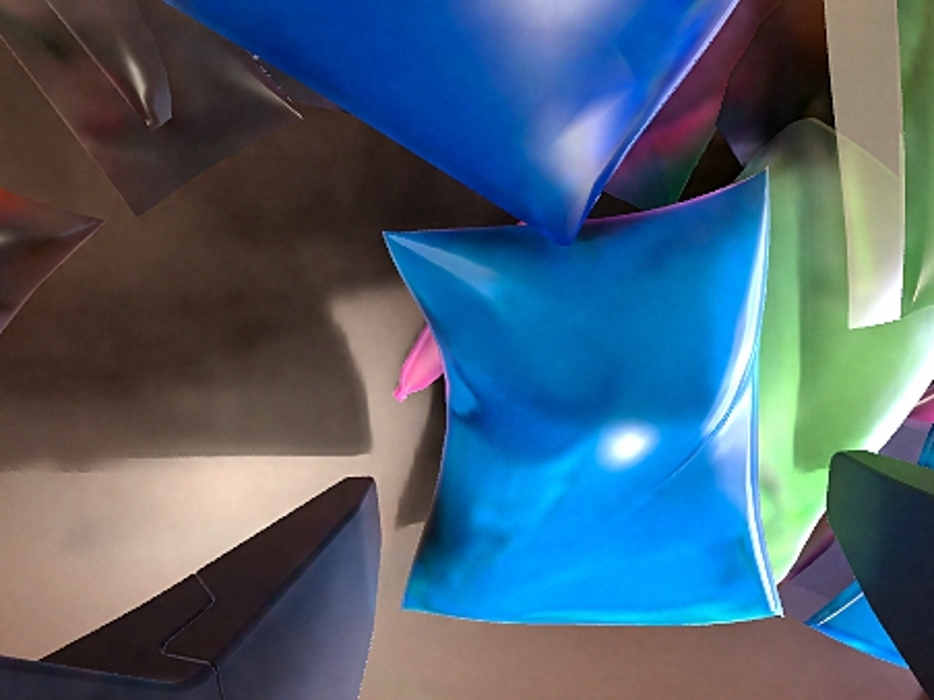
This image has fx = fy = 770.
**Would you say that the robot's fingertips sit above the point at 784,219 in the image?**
no

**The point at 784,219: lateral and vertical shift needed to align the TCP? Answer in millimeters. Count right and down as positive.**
[25, -38]

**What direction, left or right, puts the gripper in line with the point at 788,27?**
right

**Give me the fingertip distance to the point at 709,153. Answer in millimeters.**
56

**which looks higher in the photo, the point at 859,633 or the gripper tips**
the gripper tips

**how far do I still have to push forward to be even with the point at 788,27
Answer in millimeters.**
12

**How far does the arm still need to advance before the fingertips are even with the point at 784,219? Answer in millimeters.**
11

